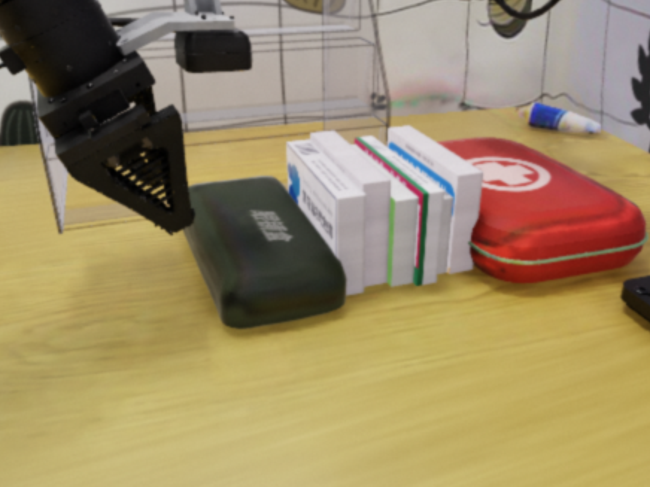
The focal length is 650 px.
true distance the dark green glasses case at (254, 249) to point (465, 152)	239mm.
the dark green glasses case at (254, 249) z-depth	441mm.
point (568, 242) or point (465, 152) farther away	Point (465, 152).
estimated 3D distance, point (216, 276) to point (532, 200)	240mm.
deeper object, point (216, 276) vs point (106, 142)	Point (216, 276).
estimated depth of point (140, 206)	388mm.
